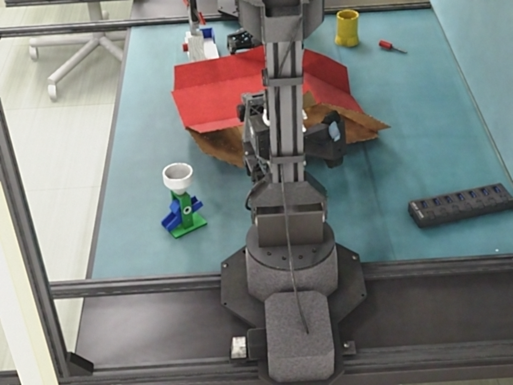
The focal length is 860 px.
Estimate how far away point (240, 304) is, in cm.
120.1
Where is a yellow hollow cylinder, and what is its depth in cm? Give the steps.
Pixel: (348, 26)
Edge pixels: (347, 10), (347, 46)
Size in pixels = 46 - 10 = 36 px
Real size ≈ 7.8 cm
Distance = focal length · real size / size in pixels = 860 · 7.8 / 36 = 186.3 cm
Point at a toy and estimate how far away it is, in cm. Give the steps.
Pixel: (181, 220)
Edge pixels: (167, 166), (187, 233)
Size in pixels = √((187 - 167)² + (233 - 166)²) = 70 px
Real size ≈ 11.4 cm
Distance = focal length · real size / size in pixels = 860 · 11.4 / 70 = 140.1 cm
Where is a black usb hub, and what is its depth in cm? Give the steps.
Pixel: (429, 216)
Edge pixels: (410, 215), (510, 194)
Size in pixels = √((510 - 410)² + (215 - 194)²) = 102 px
Real size ≈ 16.7 cm
Distance = focal length · real size / size in pixels = 860 · 16.7 / 102 = 140.8 cm
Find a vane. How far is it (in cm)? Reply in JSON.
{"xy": [194, 11], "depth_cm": 160.9}
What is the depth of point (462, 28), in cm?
176.5
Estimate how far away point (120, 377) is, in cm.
113.8
